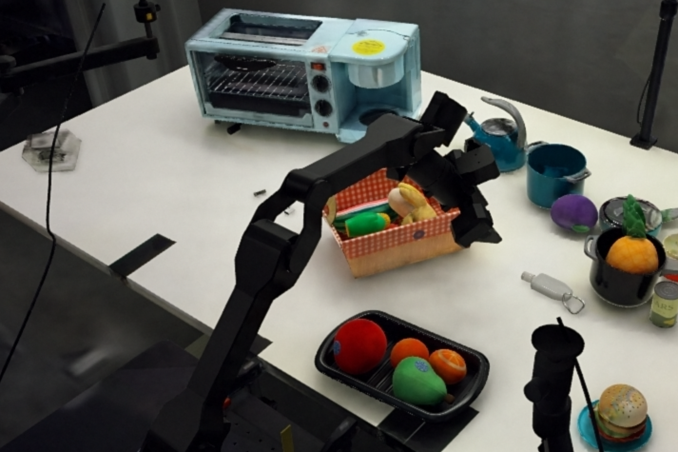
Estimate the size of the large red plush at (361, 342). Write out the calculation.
True size ~ 8.1 cm
Edge pixels: (338, 366), (378, 326)
Size in pixels = sqrt((378 - 338)**2 + (366 - 326)**2) = 57 px
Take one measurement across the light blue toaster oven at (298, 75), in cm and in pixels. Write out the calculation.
True size ~ 48.3 cm
Edge pixels: (189, 67), (421, 86)
Size in pixels = sqrt((421 - 189)**2 + (86 - 67)**2) = 233 px
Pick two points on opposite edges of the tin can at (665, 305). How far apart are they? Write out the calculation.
True size ~ 7.5 cm
Edge pixels: (662, 328), (670, 281)
Size in pixels = sqrt((670 - 662)**2 + (328 - 281)**2) = 48 px
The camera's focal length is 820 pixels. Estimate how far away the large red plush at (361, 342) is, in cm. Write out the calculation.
Distance = focal length * true size / size in pixels = 820 * 8.1 / 57 = 116.5 cm
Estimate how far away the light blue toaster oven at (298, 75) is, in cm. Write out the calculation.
Distance = focal length * true size / size in pixels = 820 * 48.3 / 233 = 170.0 cm
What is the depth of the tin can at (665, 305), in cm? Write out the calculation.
Distance = focal length * true size / size in pixels = 820 * 7.5 / 48 = 128.1 cm
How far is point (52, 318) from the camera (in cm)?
246.4
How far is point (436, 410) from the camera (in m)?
1.172
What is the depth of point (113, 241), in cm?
149.7
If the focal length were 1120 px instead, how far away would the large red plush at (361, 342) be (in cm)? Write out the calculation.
Distance = focal length * true size / size in pixels = 1120 * 8.1 / 57 = 159.2 cm
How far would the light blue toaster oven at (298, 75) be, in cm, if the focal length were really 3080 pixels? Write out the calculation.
Distance = focal length * true size / size in pixels = 3080 * 48.3 / 233 = 638.5 cm
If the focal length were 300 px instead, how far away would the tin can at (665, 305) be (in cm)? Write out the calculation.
Distance = focal length * true size / size in pixels = 300 * 7.5 / 48 = 46.9 cm
